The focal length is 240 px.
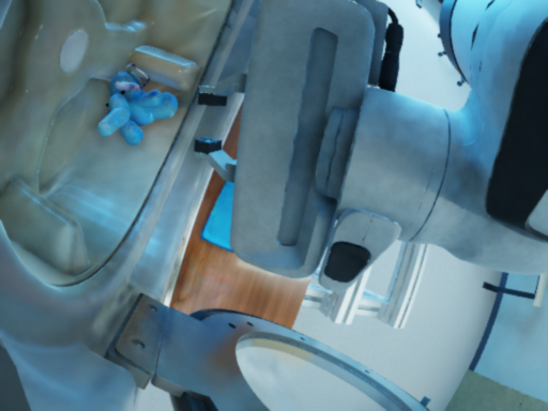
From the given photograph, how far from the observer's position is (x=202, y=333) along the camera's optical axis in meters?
0.136

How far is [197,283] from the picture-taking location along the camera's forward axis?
0.323m

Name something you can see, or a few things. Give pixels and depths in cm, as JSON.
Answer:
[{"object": "blue plush toy", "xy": [139, 109], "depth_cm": 18.3}]

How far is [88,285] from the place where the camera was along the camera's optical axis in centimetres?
8.8

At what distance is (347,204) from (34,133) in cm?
19.0

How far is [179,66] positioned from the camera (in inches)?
7.24

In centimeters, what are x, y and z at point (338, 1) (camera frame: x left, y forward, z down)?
(-3.7, 9.9, -11.5)

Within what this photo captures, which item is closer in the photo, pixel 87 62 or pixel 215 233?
pixel 87 62

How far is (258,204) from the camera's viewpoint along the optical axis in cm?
16.5

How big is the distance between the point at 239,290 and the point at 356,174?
28.8cm

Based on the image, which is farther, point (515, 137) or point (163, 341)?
point (163, 341)

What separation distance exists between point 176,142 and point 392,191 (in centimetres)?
20.0

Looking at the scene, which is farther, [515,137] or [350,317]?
[350,317]

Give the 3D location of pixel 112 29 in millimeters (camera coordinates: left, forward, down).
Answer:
(124, 121, -135)

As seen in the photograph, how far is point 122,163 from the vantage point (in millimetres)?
195

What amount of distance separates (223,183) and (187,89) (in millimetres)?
151

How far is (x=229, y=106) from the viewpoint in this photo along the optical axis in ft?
0.800

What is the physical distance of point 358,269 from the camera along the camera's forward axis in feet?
0.443
